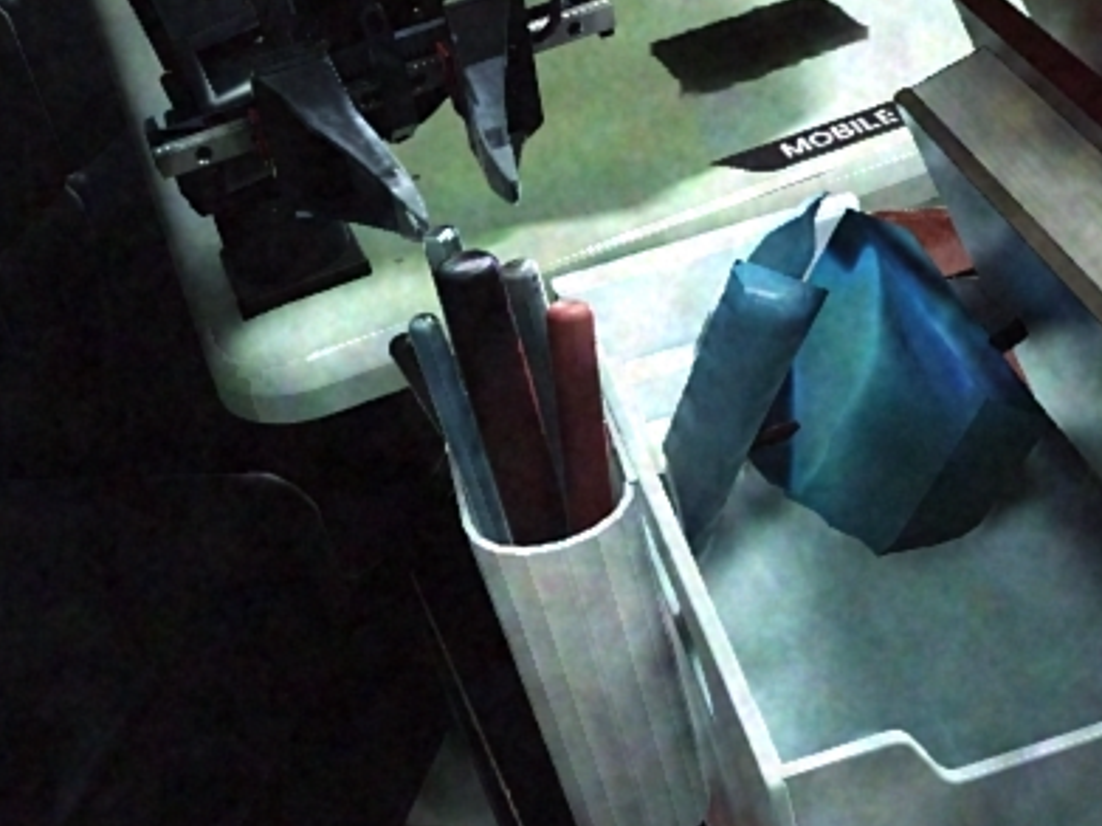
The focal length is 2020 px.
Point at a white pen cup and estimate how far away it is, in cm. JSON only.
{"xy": [590, 661], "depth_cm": 48.3}
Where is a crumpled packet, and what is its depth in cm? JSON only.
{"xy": [886, 477], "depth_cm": 52.9}
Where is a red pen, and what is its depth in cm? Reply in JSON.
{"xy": [582, 421], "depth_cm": 49.0}
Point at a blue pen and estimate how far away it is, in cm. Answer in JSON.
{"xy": [432, 367], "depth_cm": 47.8}
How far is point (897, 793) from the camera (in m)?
0.391
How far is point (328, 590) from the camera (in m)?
1.554
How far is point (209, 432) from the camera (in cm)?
163.6
